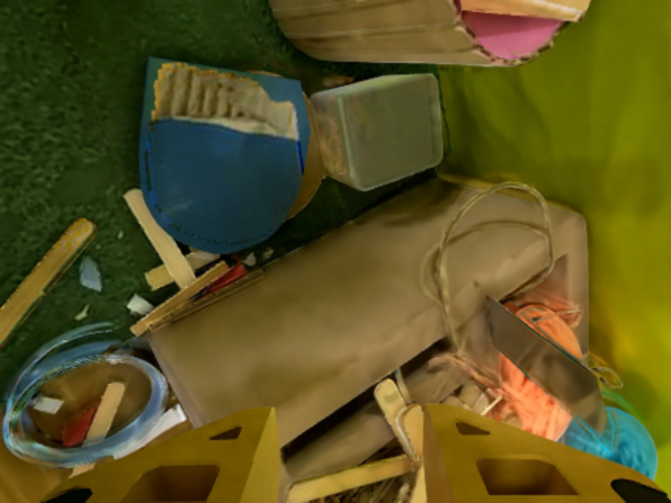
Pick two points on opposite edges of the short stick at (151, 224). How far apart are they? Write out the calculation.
True size ≈ 5.0 cm
Endpoints: (130, 188), (188, 284)
Size in the image = √((188 - 130)² + (284 - 188)²) = 112 px
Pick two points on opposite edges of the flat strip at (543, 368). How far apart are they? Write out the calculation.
True size ≈ 1.9 cm
Endpoints: (533, 381), (561, 349)
Size in the image = √((561 - 533)² + (381 - 349)²) = 43 px
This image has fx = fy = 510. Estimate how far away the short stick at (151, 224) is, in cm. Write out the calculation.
Distance = focal length × true size / size in the image = 510 × 5.0 / 112 = 22.8 cm
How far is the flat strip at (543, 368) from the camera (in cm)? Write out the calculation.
Distance = focal length × true size / size in the image = 510 × 1.9 / 43 = 22.5 cm
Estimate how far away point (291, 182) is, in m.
0.246
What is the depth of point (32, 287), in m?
0.202
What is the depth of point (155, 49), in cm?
20.3
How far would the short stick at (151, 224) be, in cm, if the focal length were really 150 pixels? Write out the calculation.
Distance = focal length × true size / size in the image = 150 × 5.0 / 112 = 6.7 cm
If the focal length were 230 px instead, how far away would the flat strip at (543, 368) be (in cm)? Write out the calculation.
Distance = focal length × true size / size in the image = 230 × 1.9 / 43 = 10.2 cm
